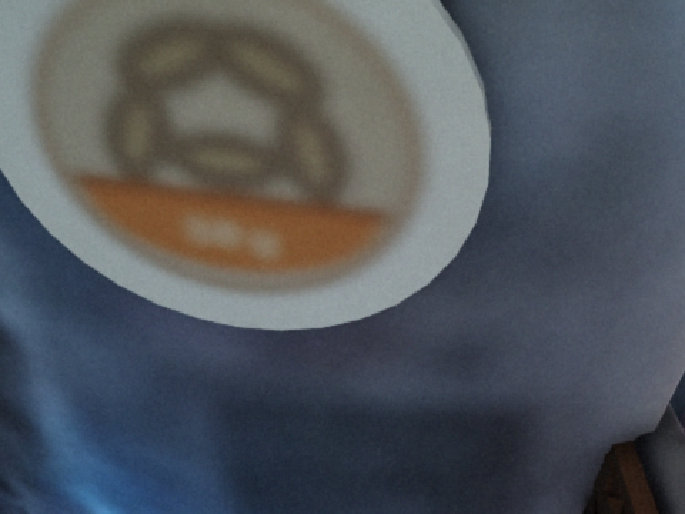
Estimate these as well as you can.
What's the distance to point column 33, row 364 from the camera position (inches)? Around 3.1 inches.
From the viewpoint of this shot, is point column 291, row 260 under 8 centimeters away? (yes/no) Yes.
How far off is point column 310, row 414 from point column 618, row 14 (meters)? roughly 0.043 meters
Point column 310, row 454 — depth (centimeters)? It's about 7.9 centimeters away.
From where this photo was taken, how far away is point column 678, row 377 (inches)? Approximately 2.8 inches.
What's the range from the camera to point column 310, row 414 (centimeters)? It's about 7.5 centimeters away.
